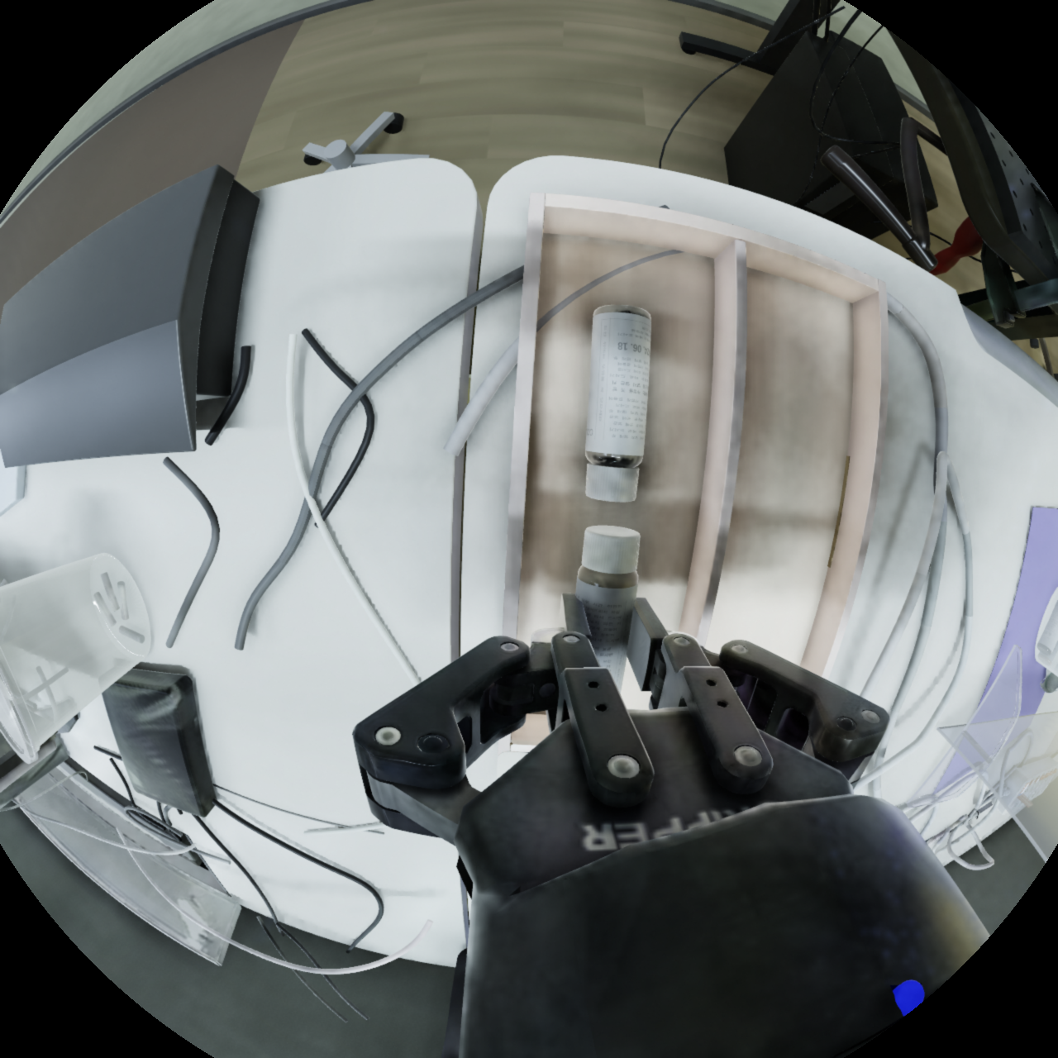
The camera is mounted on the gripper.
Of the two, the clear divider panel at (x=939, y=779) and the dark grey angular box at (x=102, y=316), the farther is the clear divider panel.
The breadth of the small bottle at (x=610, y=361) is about 2 centimeters.
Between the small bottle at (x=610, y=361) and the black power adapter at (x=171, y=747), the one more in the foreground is the small bottle.
